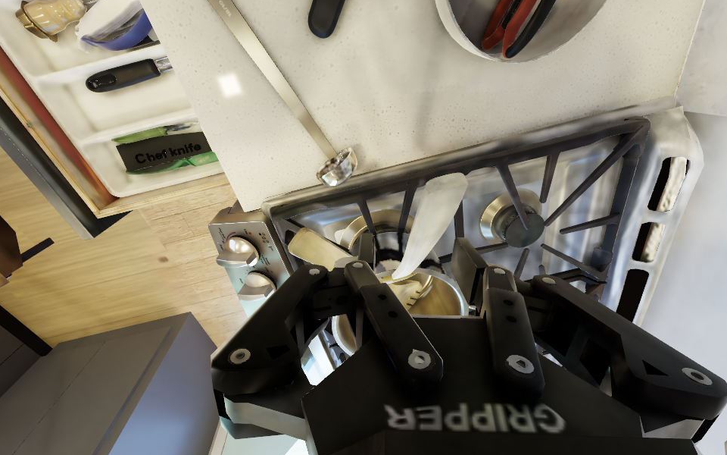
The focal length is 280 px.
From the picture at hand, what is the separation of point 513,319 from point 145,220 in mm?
1684

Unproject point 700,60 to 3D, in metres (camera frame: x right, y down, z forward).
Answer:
(0.424, -0.210, 0.355)

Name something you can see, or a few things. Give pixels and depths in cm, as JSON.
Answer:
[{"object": "steel ladle", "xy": [244, 34], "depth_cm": 30.8}, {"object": "long pale spoon", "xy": [431, 205], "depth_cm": 13.0}, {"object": "black handled utensil", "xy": [104, 84], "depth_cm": 43.6}, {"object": "open drawer", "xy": [30, 123], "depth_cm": 39.4}, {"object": "gas stove", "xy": [635, 130], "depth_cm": 36.4}]

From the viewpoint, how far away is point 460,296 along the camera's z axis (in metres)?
0.336

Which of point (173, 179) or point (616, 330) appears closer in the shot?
point (616, 330)

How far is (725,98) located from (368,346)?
1.768 ft

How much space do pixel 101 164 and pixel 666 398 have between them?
2.229 ft

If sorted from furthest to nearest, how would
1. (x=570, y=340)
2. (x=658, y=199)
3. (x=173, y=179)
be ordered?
(x=173, y=179) > (x=658, y=199) > (x=570, y=340)

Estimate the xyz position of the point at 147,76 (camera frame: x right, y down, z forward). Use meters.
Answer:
(-0.333, -0.233, 0.434)

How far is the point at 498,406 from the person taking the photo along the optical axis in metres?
0.069

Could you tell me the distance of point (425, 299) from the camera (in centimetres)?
44.8

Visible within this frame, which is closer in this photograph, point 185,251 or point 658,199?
point 658,199

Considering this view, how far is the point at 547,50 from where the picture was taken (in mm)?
292

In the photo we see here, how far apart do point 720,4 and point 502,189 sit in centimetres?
30.1

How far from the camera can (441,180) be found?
123 millimetres

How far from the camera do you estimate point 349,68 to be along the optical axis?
33.7 cm

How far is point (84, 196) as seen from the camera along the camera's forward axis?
1.482 feet

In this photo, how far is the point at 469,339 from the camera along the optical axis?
8.9cm
